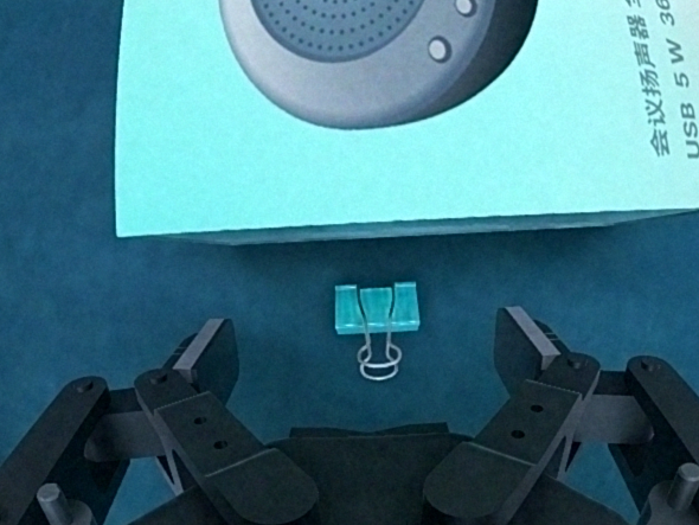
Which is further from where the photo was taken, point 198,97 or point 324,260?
point 324,260

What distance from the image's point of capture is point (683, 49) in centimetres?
9.4

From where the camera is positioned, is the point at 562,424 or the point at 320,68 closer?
the point at 562,424

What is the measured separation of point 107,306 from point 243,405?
3.00 inches

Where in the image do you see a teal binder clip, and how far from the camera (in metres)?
(390, 305), 0.177 metres

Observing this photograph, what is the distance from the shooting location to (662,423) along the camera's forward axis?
0.248 feet

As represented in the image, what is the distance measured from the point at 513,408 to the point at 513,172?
50 mm

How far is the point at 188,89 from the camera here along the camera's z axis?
10.0 cm

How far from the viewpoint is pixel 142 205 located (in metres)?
0.10

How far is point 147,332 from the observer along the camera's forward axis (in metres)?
0.19

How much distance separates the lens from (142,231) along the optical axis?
101 mm

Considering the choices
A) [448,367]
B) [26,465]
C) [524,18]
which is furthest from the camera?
[448,367]

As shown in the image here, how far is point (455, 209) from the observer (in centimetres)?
9.8

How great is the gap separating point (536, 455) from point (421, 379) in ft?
0.40

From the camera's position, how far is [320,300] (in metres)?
0.19

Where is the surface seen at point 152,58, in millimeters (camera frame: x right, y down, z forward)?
(-48, -50, 100)

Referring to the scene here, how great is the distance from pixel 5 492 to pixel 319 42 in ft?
0.37

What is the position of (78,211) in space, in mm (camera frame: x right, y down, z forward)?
(-125, -23, 189)
